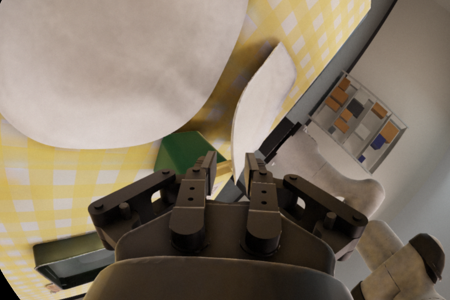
left/right distance from the fingertips to pixel (91, 194)
Report lengths in millimetres. Leave out the unit. Positive means left. +177
Is pixel (315, 57) leftward or rightward of the gripper? right
How far is pixel (91, 194) from me, looking through this camera (millimetres)? Leave out the unit. 177
